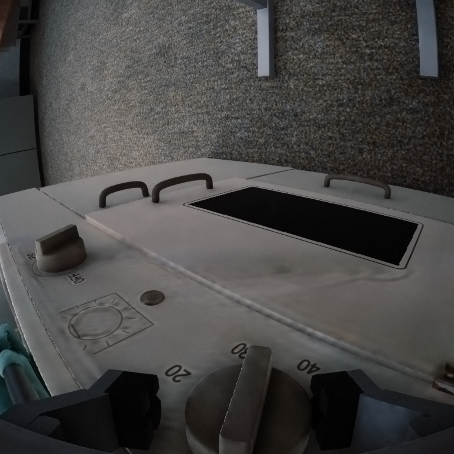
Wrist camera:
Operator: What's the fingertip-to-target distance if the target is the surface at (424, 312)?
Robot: 104 mm, roughly.
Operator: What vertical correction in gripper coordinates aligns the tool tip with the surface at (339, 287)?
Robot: The TCP, moving up or down in the gripper frame to center on the surface at (339, 287), needs to go 21 mm up.
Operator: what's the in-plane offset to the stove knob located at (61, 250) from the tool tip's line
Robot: Slide 112 mm to the left and 39 mm up.
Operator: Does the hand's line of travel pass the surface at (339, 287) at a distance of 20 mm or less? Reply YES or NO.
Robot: NO
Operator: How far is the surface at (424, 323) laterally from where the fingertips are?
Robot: It's 89 mm to the right.
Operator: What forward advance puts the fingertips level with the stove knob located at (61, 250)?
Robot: 87 mm.
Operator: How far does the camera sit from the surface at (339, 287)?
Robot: Maybe 150 mm.
